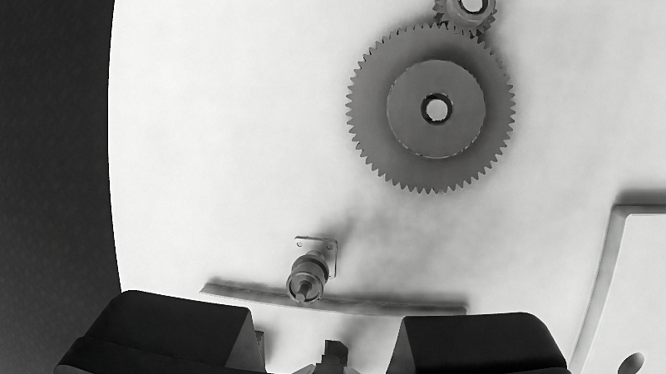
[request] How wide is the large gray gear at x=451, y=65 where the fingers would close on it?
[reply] 6.1 cm.
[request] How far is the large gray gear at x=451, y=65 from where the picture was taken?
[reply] 12.5 cm.
